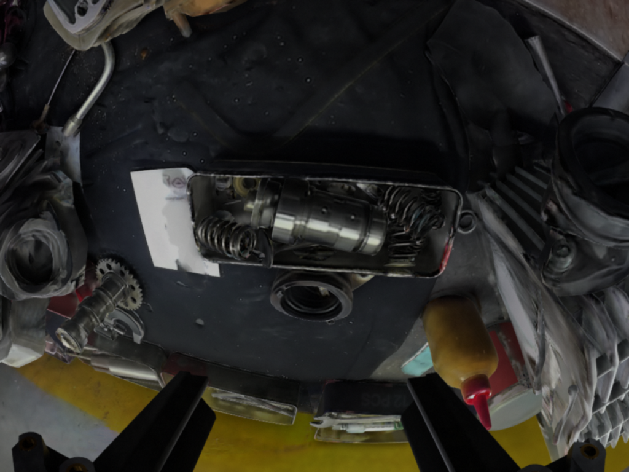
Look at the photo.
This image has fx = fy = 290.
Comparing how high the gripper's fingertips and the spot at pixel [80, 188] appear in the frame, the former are lower.
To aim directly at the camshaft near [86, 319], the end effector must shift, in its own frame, down.
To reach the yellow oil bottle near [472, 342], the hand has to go right.
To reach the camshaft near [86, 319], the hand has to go left.
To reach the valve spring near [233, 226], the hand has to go left.
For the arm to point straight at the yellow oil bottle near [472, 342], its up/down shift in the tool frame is 2.8 cm down.
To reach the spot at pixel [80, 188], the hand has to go left.
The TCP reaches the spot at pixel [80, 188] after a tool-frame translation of 22.6 cm left, 9.6 cm up and 12.1 cm forward.
